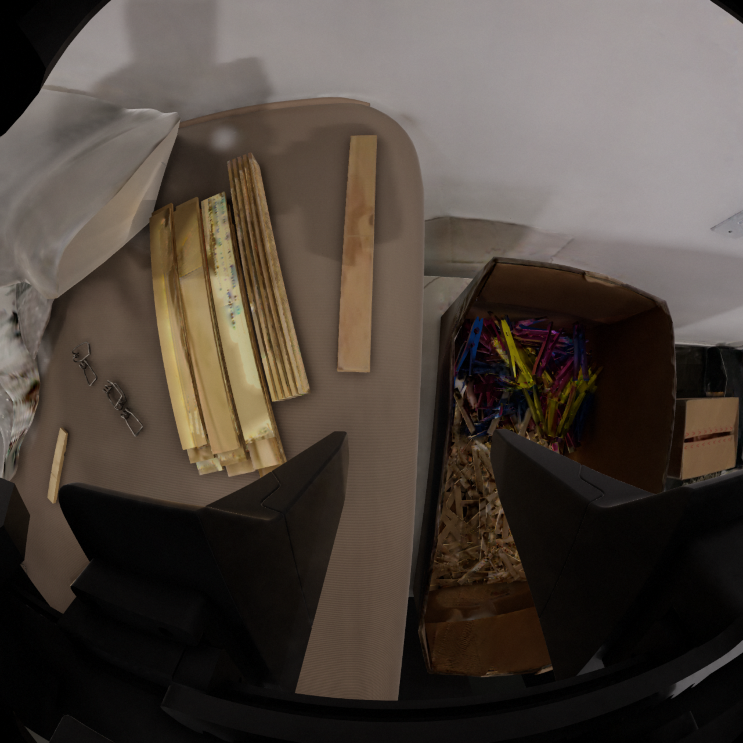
How wide is the wooden slat at pixel 360,291, for grasping purposes, in cm? Return JSON. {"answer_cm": 1.9}
At what distance from the camera does the dark blue peg at pixel 580,346 appear, in cm? Return JSON. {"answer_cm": 47.3}
Depth estimate for the wooden slat at pixel 360,291, please. Give it in cm. Return JSON. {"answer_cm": 20.9}
Checking: how far is the dark blue peg at pixel 580,346 from the wooden slat at pixel 360,291, in cm? Return JSON. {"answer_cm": 41.6}
